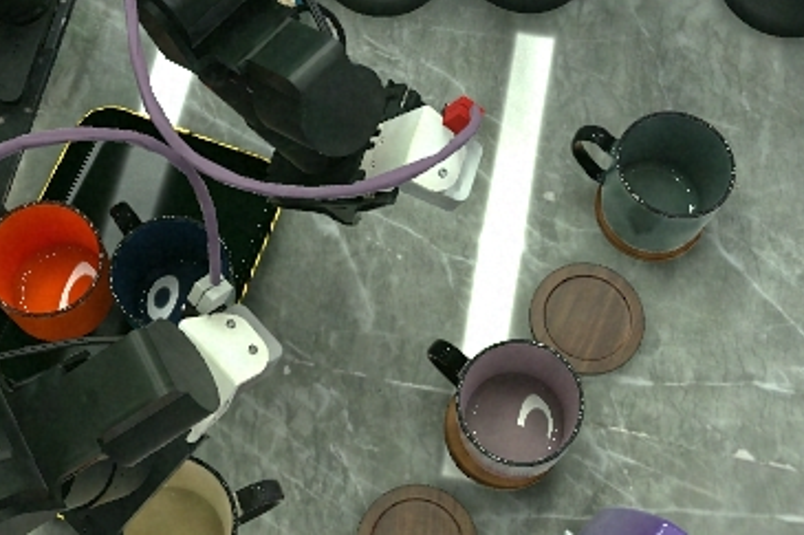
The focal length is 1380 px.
Between the orange cup @ [47, 256] and the dark brown coaster @ [604, 331], how far is it?
A. 70 centimetres
B. 44 centimetres
Answer: B.
How wide should I open the fingers to get around the grey-green cup @ [648, 170]?
A. 6 centimetres
B. 11 centimetres
Answer: B.
